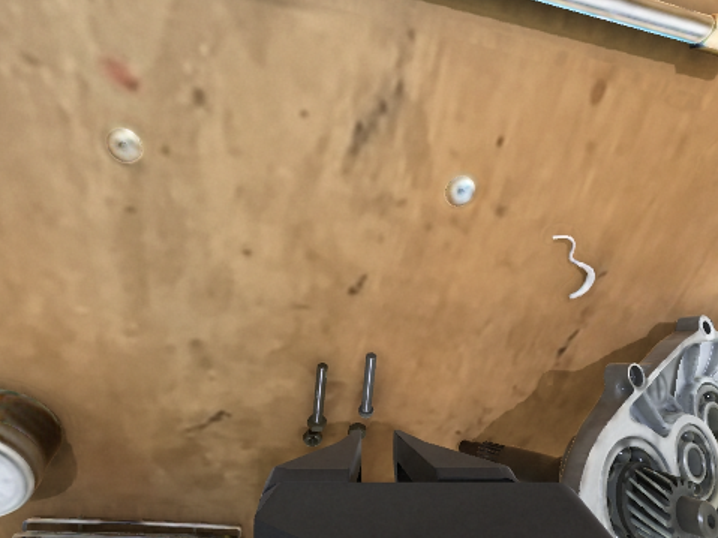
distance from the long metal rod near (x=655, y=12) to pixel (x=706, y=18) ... 2 cm
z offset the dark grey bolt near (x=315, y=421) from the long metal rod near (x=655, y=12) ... 7 cm
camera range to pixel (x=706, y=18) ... 15 cm
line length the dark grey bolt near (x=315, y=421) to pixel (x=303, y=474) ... 13 cm
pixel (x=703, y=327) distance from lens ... 21 cm
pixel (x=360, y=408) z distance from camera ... 22 cm
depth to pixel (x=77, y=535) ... 23 cm
